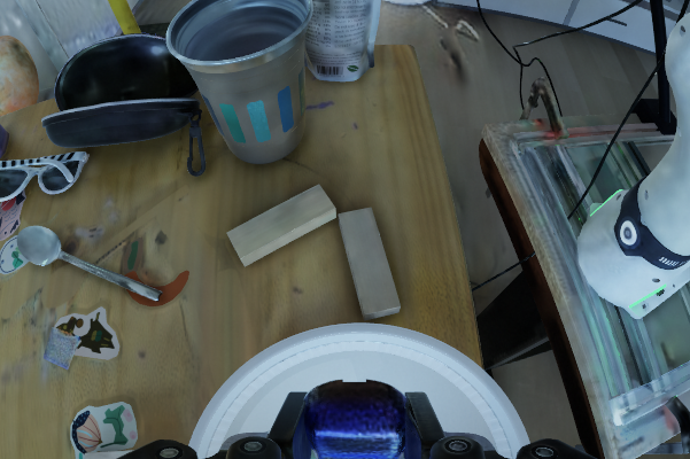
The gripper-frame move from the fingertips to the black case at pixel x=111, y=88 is 24.3 centimetres left, 21.4 centimetres up and 22.8 centimetres forward.
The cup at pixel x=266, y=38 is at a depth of 28.1 centimetres.
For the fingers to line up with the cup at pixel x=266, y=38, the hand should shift 7.0 centimetres left.
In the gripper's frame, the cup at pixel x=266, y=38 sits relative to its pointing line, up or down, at 21.5 centimetres up.
